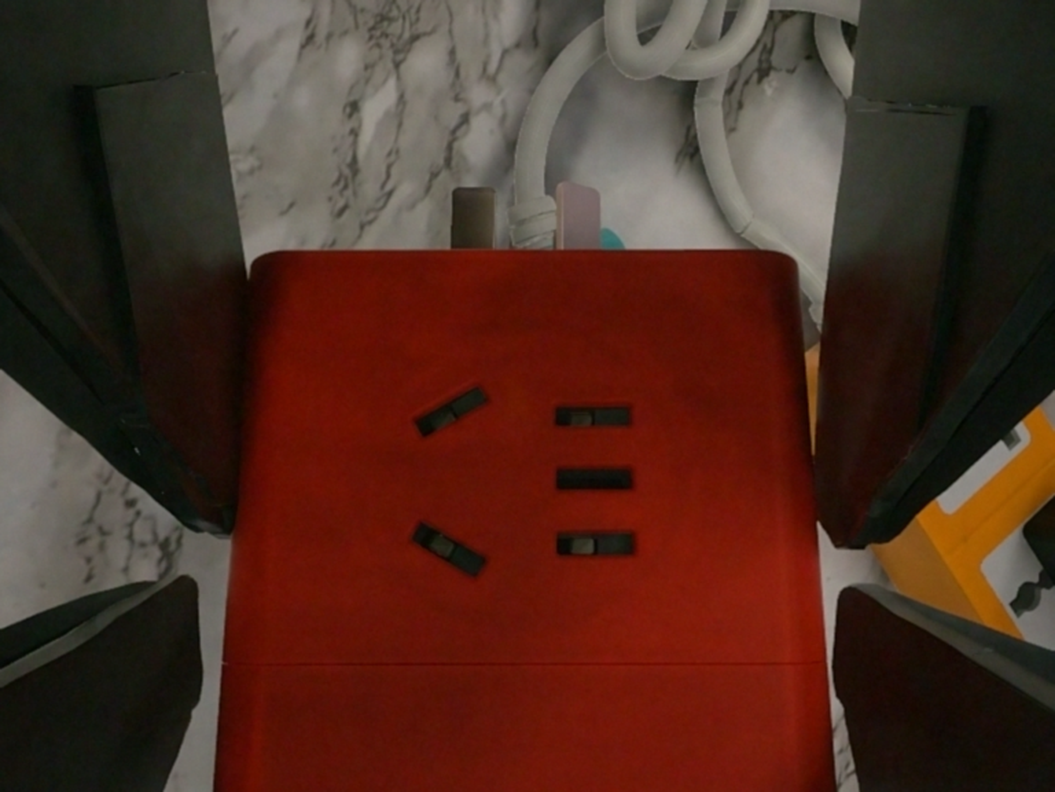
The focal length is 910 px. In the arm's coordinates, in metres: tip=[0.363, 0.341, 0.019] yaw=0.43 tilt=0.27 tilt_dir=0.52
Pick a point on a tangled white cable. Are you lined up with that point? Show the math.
Tangled white cable: at (665, 48)
Going straight down, the gripper lands at: (448, 642)
Error right in the picture ≈ 0.053 m
Error up in the picture ≈ 0.113 m
Picture right, in the arm's axes = (cos(yaw), sin(yaw)) = (cos(0.43), sin(0.43)) = (0.909, 0.417)
Picture up, in the arm's axes = (-sin(yaw), cos(yaw)) = (-0.417, 0.909)
Move = error right × picture right + error up × picture up = 0.053 × (0.909, 0.417) + 0.113 × (-0.417, 0.909) = (0.001, 0.125) m
Target = tip + move = (0.363, 0.341) + (0.001, 0.125) = (0.364, 0.466) m
Length of the move = √(0.001² + 0.125²) = 0.125 m
Lined up (within 0.02 m)? 0.125 ≥ 0.02, so no
